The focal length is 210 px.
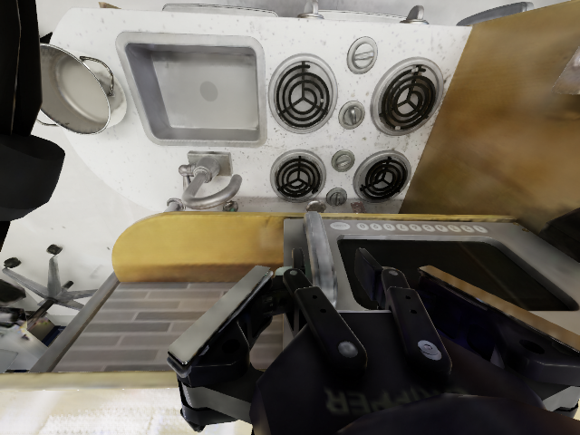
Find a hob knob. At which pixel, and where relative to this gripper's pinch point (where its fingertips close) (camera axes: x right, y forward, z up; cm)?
(360,57), offset (9.0, 18.9, 30.6)

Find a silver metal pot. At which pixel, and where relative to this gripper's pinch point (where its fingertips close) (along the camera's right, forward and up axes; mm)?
[81, 104], offset (-434, 236, 250)

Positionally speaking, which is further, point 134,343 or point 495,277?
point 134,343

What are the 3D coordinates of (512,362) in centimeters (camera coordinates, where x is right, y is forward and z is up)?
(7.5, 7.1, -4.9)

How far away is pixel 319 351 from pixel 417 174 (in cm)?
53.1

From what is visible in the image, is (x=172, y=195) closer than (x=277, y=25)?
No

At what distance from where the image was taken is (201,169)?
409 millimetres

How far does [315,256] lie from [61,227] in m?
1.775

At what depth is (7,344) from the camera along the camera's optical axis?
1099 millimetres

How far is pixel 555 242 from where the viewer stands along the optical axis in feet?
0.773

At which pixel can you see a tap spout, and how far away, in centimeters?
[235,186], 33.7 centimeters

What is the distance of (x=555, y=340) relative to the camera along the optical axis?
0.070 m

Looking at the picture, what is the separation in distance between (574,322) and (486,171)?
0.238 m

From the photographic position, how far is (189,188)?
0.358 metres

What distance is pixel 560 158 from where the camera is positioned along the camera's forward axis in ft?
0.783

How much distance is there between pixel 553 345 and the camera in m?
0.072

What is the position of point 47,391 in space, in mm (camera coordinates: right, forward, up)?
(-140, 121, -101)

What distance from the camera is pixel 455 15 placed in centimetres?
76.3

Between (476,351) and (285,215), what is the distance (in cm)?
20.8

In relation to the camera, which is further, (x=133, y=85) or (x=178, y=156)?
(x=178, y=156)
